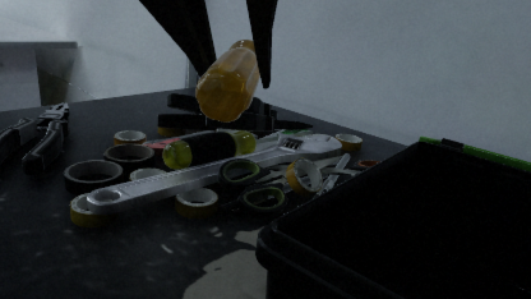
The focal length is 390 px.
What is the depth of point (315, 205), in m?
0.19
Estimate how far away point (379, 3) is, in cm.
52.2
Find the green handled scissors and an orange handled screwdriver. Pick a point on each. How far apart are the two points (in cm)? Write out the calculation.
Green handled scissors: at (268, 189), depth ≈ 34.0 cm
Orange handled screwdriver: at (226, 78), depth ≈ 18.3 cm
Gap in the image plane ≈ 6.8 cm
Depth gap = 34.0 - 18.3 = 15.7 cm
Total distance = sqrt(gap in the image plane^2 + depth gap^2) = sqrt(6.8^2 + 15.7^2) = 17.1 cm
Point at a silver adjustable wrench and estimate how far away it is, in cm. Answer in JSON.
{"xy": [174, 185], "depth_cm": 31.5}
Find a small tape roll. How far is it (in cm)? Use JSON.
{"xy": [75, 208], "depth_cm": 29.1}
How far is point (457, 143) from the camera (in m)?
0.28
